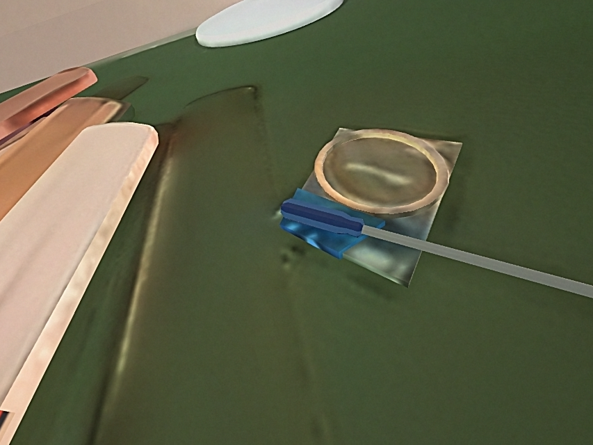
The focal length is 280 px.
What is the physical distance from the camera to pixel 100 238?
9.31 inches

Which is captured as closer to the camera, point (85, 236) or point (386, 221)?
point (386, 221)

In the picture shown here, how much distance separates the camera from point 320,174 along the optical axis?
0.796 ft

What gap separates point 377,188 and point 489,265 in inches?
3.65

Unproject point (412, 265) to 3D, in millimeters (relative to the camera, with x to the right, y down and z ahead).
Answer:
(70, 26, 177)

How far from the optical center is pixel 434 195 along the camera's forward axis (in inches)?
8.02

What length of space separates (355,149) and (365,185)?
5.2 centimetres

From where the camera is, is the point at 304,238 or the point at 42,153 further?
the point at 42,153

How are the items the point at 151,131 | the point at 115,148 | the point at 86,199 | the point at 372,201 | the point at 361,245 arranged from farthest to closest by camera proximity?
the point at 151,131
the point at 115,148
the point at 86,199
the point at 372,201
the point at 361,245

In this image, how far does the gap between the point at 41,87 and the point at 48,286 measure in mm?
506

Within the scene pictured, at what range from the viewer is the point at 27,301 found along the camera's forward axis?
185 millimetres

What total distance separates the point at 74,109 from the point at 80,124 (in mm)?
52

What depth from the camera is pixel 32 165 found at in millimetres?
320

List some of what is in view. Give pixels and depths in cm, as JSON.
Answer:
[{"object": "blue handled screwdriver", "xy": [336, 217], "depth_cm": 18.9}, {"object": "brown wooden bat", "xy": [30, 105], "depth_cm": 44.0}]

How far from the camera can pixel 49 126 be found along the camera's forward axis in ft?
1.24

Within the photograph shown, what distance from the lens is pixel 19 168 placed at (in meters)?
0.31

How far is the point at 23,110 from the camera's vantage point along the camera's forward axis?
0.43m

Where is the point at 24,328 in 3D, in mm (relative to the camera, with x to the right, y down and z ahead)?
(-179, 70, 173)
